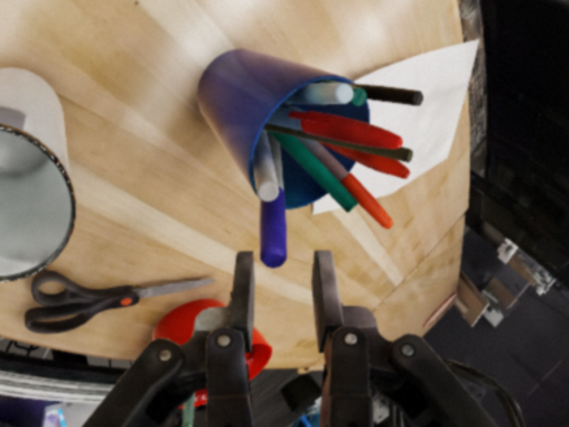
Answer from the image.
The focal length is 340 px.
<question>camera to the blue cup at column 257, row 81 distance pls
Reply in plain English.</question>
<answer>As far as I can tell, the blue cup at column 257, row 81 is 164 millimetres from the camera.</answer>
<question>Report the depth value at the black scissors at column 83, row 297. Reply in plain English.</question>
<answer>In camera coordinates, the black scissors at column 83, row 297 have a depth of 253 millimetres.</answer>
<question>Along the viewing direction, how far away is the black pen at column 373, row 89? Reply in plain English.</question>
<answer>In this image, the depth of the black pen at column 373, row 89 is roughly 138 millimetres.</answer>
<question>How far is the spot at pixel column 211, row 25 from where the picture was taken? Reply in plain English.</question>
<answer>The range from the camera to the spot at pixel column 211, row 25 is 193 millimetres.</answer>
